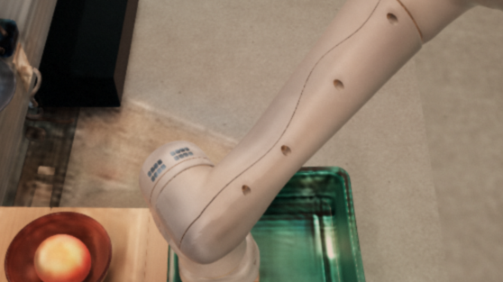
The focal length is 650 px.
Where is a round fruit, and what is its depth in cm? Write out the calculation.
Location: (74, 266)
Edge pixels: (34, 261), (90, 261)
Apparent size = 90 − 34 = 56 px
Physical size ≈ 7.3 cm
Distance = focal length × physical size ÷ apparent size = 650 × 7.3 ÷ 56 = 84.7 cm
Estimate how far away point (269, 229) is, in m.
1.001
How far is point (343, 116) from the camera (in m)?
0.637
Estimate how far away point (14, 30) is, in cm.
124.1
